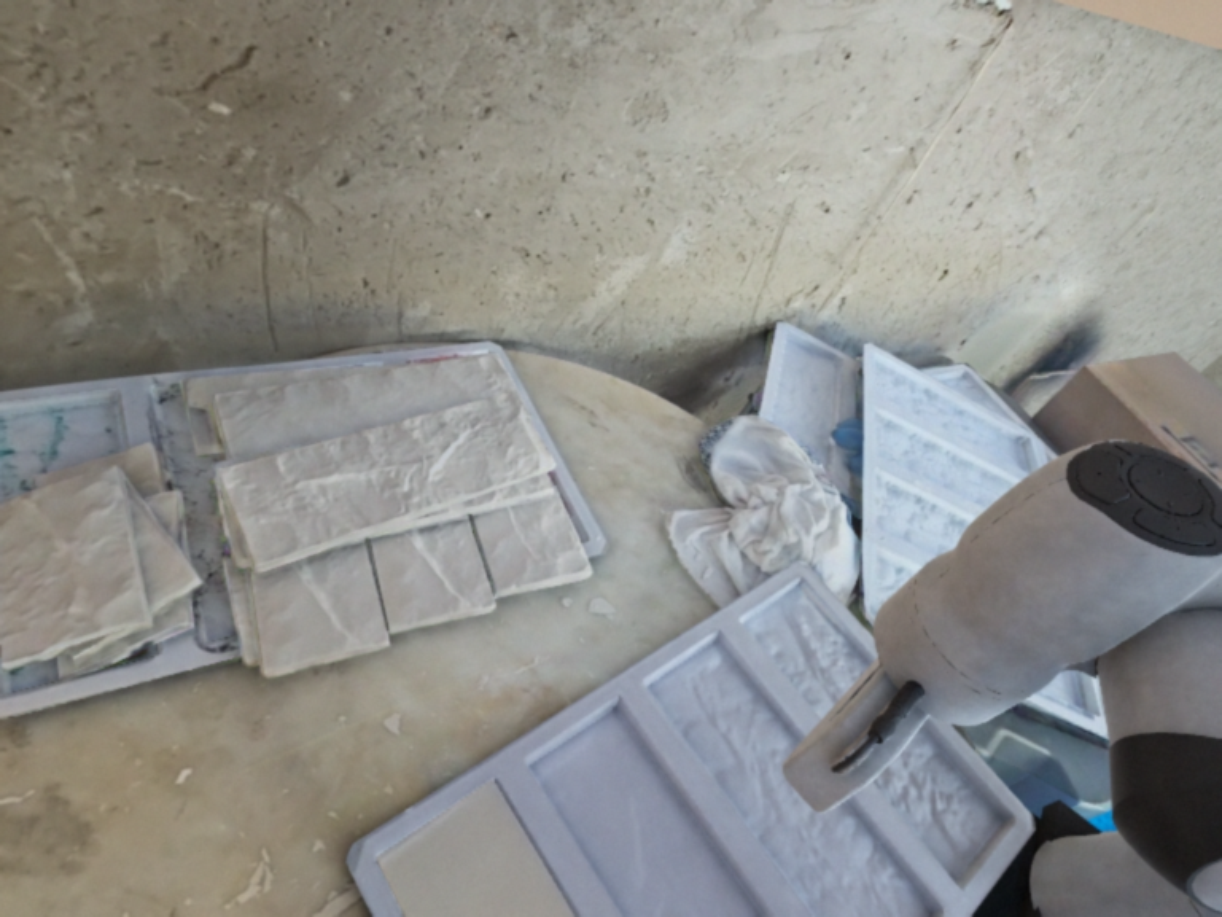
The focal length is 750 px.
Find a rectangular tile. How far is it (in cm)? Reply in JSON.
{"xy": [328, 492], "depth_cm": 67.5}
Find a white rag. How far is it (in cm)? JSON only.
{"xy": [729, 546], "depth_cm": 85.4}
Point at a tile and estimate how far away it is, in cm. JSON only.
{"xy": [301, 607], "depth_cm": 63.8}
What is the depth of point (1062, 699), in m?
0.87
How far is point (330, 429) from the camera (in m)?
0.74
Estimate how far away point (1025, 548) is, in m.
0.36
